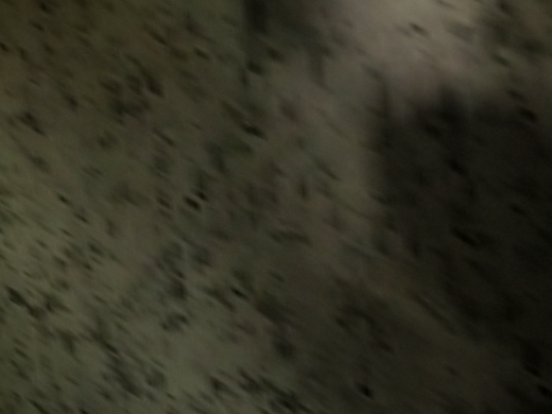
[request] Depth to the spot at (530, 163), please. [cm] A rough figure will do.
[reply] 84 cm
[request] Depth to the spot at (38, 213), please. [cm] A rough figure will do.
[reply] 101 cm
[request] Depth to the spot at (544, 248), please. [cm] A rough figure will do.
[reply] 85 cm
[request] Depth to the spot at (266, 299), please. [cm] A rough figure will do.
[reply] 94 cm
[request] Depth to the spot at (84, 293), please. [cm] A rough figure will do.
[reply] 101 cm
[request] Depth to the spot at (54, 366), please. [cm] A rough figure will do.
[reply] 104 cm
